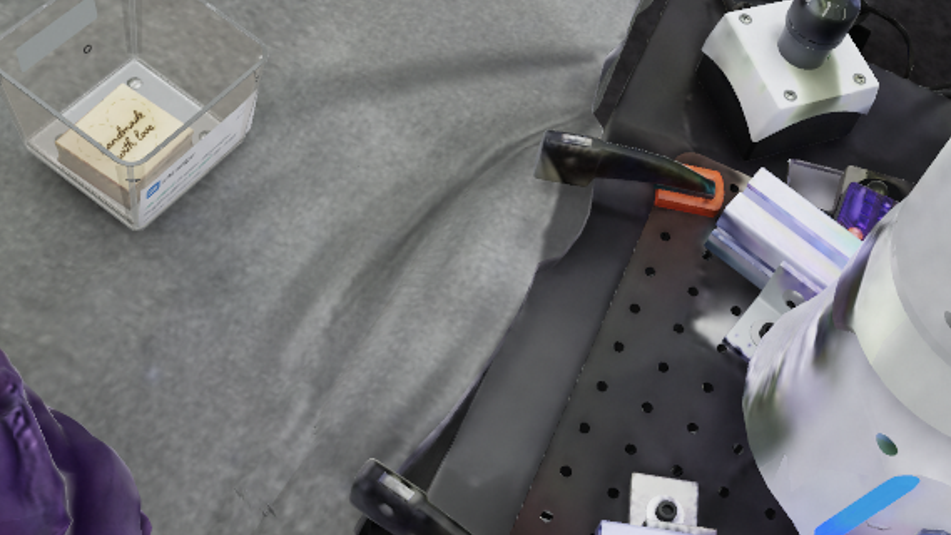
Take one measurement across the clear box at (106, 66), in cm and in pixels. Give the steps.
Real size ≈ 11.9 cm
Opposite edges: (33, 11), (225, 157)
Size in pixels = √((225 − 33)² + (157 − 11)²) = 241 px
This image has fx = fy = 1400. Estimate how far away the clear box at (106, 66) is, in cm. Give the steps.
Depth = focal length × real size ÷ size in pixels = 1400 × 11.9 ÷ 241 = 69.1 cm
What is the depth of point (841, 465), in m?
0.589
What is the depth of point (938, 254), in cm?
50.9
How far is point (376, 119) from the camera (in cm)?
79.2
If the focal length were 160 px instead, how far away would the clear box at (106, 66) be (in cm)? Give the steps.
Depth = focal length × real size ÷ size in pixels = 160 × 11.9 ÷ 241 = 7.9 cm
